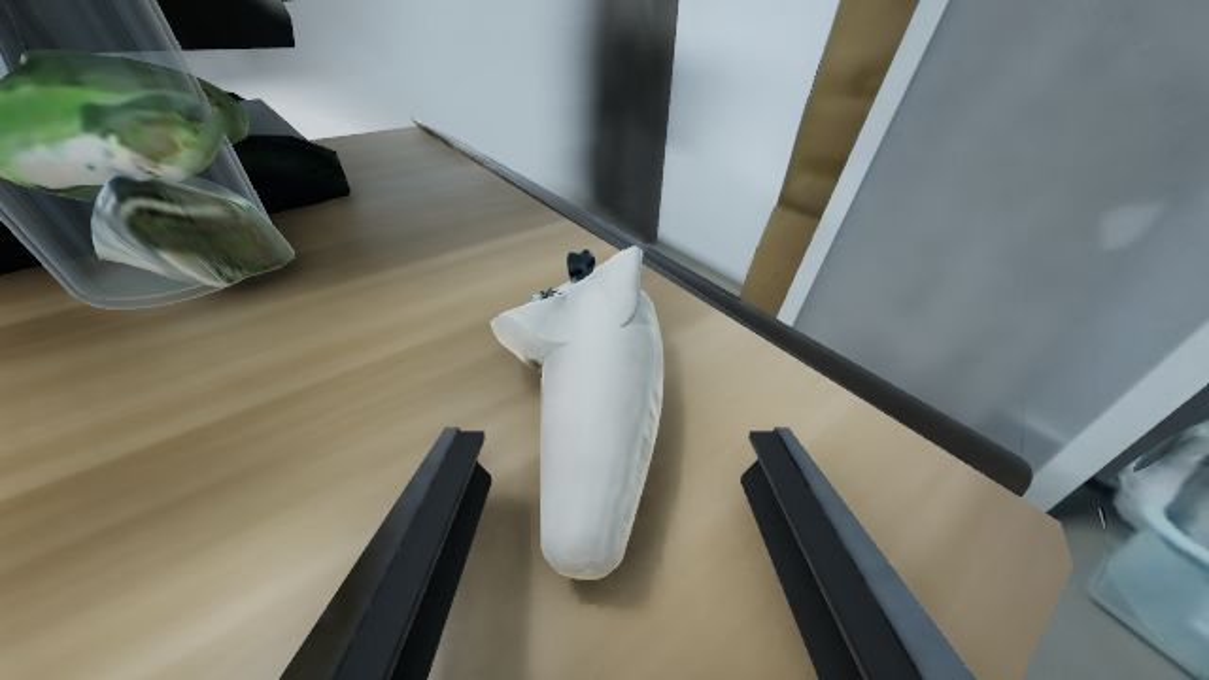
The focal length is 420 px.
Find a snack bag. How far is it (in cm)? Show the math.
Location: (240, 244)
Opposite edges: (180, 264), (227, 196)
Size in pixels = √((227 − 180)² + (264 − 196)²) = 83 px
Actual size ≈ 4.3 cm
Depth = focal length × actual size ÷ size in pixels = 420 × 4.3 ÷ 83 = 21.8 cm
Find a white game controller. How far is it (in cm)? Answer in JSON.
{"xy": [580, 346], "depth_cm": 13.9}
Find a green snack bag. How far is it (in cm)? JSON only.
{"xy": [176, 138], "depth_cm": 19.8}
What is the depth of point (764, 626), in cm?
11.4
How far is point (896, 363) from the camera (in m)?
1.057
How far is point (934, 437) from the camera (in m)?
0.169
